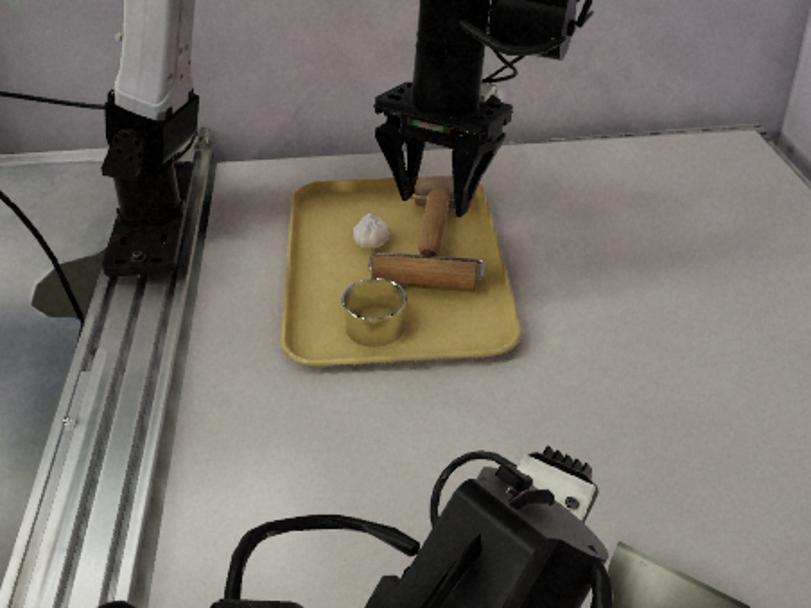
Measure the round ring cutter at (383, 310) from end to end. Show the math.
Real span: about 5.6 cm
Edges: (344, 317), (405, 307)
Span in pixels = sqrt((405 - 344)^2 + (317 - 307)^2) = 62 px
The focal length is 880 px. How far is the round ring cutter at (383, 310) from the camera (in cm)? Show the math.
Distance = focal length * real span / span in pixels = 880 * 5.6 / 62 = 79.5 cm
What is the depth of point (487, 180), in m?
1.052
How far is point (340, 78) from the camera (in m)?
1.079
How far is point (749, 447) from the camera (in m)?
0.704
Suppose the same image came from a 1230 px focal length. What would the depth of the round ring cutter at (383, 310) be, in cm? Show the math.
Distance = focal length * real span / span in pixels = 1230 * 5.6 / 62 = 111.1 cm
